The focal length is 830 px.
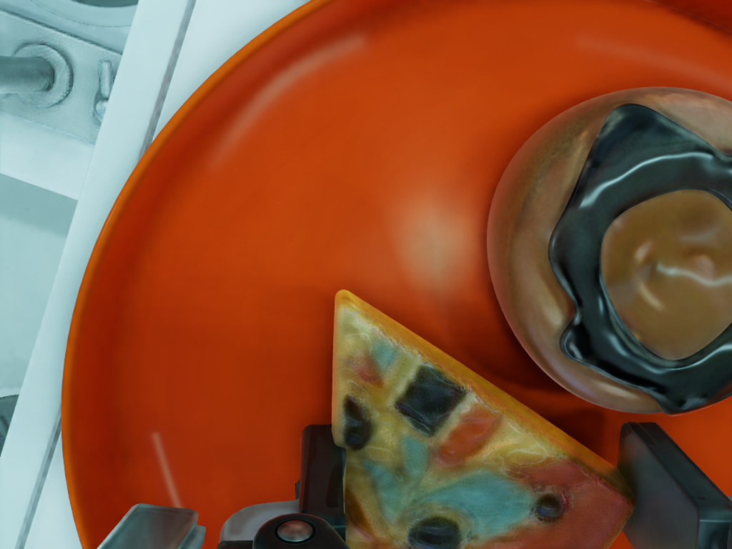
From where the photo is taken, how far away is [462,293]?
166 mm

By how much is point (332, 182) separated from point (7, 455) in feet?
0.28

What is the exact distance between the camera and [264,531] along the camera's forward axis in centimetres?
11.7

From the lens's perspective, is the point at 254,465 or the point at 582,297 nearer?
the point at 582,297

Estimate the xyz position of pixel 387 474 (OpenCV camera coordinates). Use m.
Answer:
(0.004, 0.036, 0.149)

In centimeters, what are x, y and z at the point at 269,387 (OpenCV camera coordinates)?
(-2.0, 2.3, 16.8)

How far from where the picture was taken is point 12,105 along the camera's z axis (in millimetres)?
499

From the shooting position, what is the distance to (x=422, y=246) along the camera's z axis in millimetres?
163

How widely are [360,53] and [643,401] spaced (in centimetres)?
8.2

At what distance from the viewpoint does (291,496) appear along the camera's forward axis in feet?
0.57

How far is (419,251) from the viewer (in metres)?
0.16

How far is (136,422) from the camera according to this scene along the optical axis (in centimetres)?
16.9

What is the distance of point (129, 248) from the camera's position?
0.15 meters

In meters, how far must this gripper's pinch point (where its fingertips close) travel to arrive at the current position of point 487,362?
0.02

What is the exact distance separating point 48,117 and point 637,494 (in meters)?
0.45

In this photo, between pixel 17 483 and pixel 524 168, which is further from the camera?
pixel 17 483

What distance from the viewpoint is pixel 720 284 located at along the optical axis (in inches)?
5.66

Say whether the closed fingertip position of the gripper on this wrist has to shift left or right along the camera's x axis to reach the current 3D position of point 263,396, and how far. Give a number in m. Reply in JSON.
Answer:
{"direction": "left", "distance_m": 0.044}

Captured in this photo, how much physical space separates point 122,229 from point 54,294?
2.6 cm

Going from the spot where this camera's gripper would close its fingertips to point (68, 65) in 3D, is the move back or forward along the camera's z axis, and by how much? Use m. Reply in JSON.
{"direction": "forward", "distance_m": 0.323}

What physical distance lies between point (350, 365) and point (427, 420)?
1.7 cm

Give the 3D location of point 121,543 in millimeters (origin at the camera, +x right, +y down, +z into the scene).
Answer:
(-31, 34, 106)

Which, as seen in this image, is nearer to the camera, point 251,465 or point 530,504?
point 530,504

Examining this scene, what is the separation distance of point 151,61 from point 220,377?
6.3cm

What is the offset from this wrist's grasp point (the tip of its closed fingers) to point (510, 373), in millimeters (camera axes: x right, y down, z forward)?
(7, -17, 1)
